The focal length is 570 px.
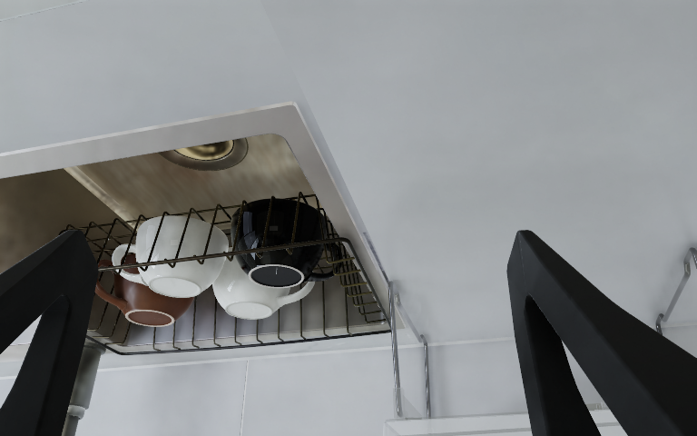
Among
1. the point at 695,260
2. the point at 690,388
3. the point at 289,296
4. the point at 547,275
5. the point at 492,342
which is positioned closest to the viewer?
the point at 690,388

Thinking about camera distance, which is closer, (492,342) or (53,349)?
(53,349)

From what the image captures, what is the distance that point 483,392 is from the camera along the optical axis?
725mm

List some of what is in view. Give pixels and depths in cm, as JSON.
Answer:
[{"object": "dark wire sink rack", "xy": [257, 251], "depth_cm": 51.8}, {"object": "clear acrylic shelf riser", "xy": [403, 428], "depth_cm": 50.8}]

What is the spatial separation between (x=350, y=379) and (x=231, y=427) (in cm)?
17.9

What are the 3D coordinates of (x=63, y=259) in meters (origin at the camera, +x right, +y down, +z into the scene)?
(-0.061, 0.009, 0.121)

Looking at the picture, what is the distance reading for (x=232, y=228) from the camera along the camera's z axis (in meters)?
0.60

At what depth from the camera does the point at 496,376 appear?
730mm

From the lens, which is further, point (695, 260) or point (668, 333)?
point (668, 333)

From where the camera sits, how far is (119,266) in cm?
54.6

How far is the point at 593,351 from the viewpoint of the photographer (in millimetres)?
92

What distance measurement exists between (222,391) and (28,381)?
0.74 metres

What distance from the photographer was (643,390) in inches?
3.08

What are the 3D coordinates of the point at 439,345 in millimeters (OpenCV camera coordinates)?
(124, 173, 769)

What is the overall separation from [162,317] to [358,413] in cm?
28.3

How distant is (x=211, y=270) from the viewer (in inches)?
24.65

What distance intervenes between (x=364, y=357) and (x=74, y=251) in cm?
69.2

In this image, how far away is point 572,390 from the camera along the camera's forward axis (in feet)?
0.38
